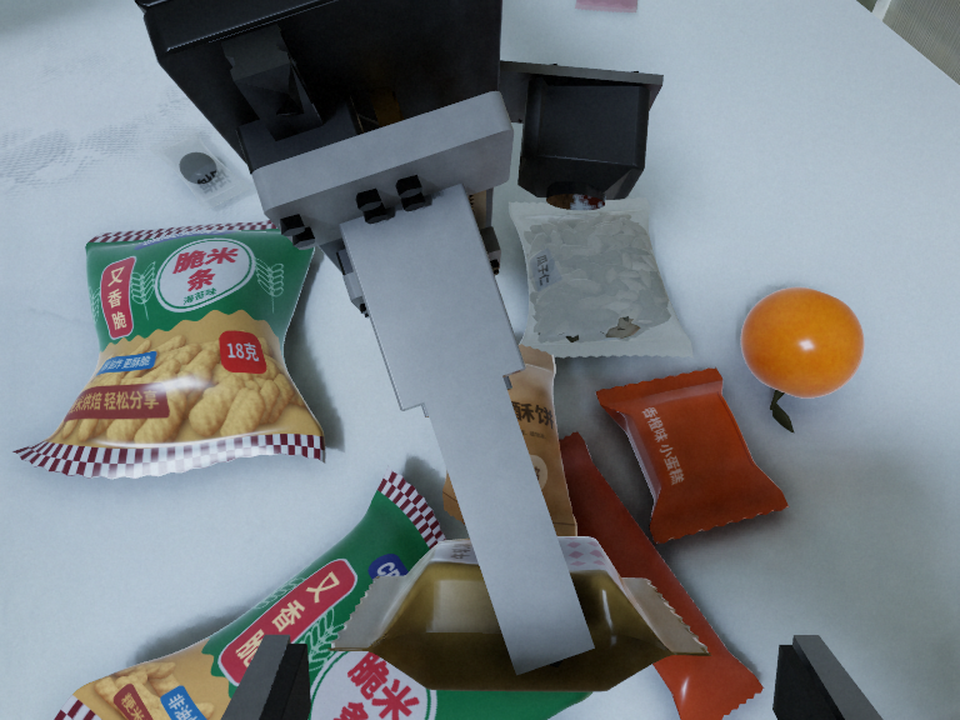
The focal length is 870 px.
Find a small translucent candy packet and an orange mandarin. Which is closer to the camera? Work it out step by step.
Small translucent candy packet: pixel (209, 185), depth ≈ 41.3 cm
Orange mandarin: pixel (783, 346), depth ≈ 32.6 cm
Compare the depths: 32.6 < 41.3
Answer: orange mandarin
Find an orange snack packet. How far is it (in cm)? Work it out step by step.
Position in the image: (689, 425)
Opposite edges: (663, 378), (722, 526)
Apparent span = √((722 - 663)² + (526 - 378)²) = 159 px
Real span ≈ 6.4 cm
Distance from the camera = focal length · real span / apparent span = 870 · 6.4 / 159 = 35.0 cm
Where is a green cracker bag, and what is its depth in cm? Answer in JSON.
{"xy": [194, 343], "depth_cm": 32.0}
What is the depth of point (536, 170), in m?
0.170
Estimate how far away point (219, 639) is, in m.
0.265
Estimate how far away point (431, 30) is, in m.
0.117
